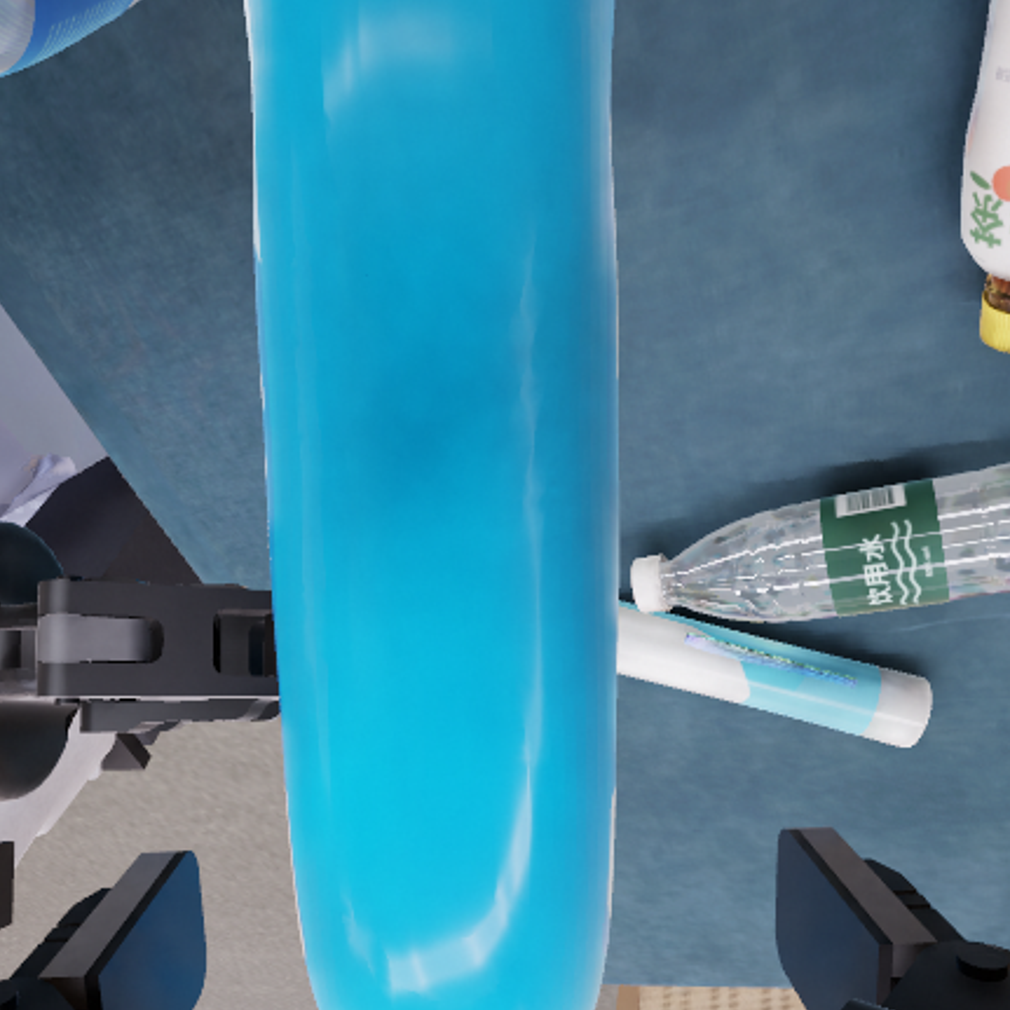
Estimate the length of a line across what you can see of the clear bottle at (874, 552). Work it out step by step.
Actual span ≈ 6.4 cm
Opposite edges: (864, 490), (885, 611)
Apparent span = √((885 - 864)² + (611 - 490)²) = 123 px
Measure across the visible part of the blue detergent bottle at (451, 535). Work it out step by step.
Actual span ≈ 5.5 cm
Opposite edges: (269, 538), (618, 534)
Apparent span = √((618 - 269)² + (538 - 534)²) = 349 px
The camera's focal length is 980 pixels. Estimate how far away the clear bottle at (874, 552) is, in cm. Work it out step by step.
Distance from the camera = focal length · actual span / apparent span = 980 · 6.4 / 123 = 51.0 cm
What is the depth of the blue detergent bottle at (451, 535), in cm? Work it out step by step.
Distance from the camera = focal length · actual span / apparent span = 980 · 5.5 / 349 = 15.4 cm
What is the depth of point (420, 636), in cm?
14.4
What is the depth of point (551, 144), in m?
0.129
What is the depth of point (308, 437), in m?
0.142
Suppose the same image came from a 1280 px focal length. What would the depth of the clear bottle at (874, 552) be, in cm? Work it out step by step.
Distance from the camera = focal length · actual span / apparent span = 1280 · 6.4 / 123 = 66.6 cm
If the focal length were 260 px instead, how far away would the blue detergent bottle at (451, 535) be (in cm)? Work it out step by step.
Distance from the camera = focal length · actual span / apparent span = 260 · 5.5 / 349 = 4.1 cm
